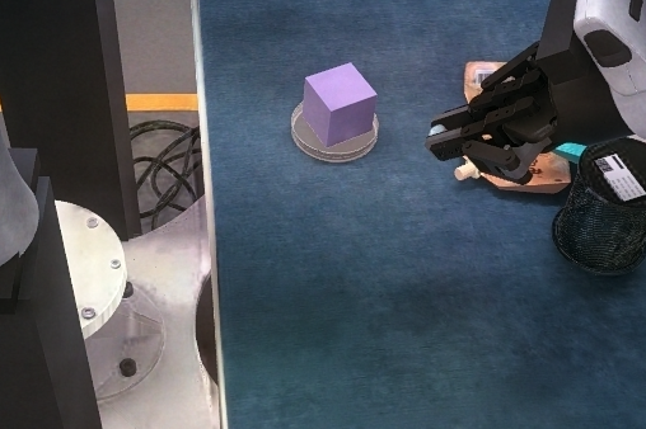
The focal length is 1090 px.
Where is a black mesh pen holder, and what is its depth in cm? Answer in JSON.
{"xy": [604, 171], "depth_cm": 93.0}
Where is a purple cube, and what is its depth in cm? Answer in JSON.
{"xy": [342, 104], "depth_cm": 100.2}
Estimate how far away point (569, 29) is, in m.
0.707
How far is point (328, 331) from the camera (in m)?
0.912
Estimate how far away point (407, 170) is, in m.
1.038
